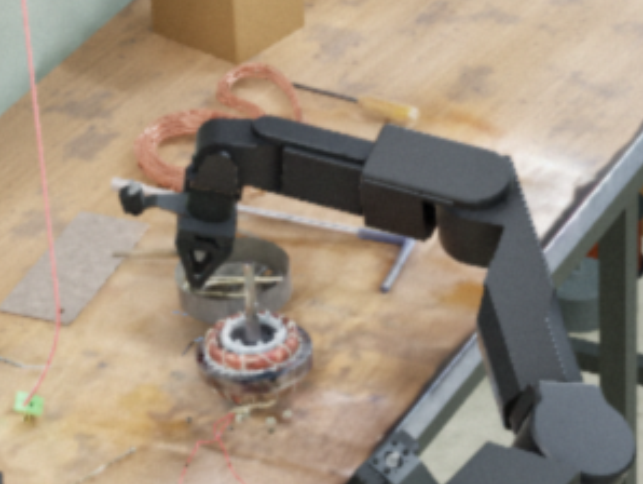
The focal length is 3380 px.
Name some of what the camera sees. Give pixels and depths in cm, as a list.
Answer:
- metal plate (83, 253): 418.9 cm
- stator ring (270, 368): 386.8 cm

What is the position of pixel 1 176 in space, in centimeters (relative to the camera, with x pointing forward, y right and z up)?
(436.5, -41.5, 8.5)

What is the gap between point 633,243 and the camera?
4.57 m

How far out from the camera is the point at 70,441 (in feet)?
12.67

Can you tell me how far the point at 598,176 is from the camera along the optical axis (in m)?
4.29

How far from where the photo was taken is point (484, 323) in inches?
144.96

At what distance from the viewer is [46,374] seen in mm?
3979

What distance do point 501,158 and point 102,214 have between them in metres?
0.68

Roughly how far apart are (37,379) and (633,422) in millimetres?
1080

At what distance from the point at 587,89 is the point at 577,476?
1093 mm

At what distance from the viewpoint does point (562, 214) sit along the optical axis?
13.831ft

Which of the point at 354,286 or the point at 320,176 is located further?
the point at 354,286

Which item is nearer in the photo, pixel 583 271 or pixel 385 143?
pixel 385 143

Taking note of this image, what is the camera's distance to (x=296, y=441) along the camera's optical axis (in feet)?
12.60

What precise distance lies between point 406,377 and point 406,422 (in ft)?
0.29

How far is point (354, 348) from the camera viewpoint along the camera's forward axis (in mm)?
3993

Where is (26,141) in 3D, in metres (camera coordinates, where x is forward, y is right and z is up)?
(4.434, -0.388, 0.132)

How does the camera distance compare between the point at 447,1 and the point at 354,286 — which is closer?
the point at 354,286
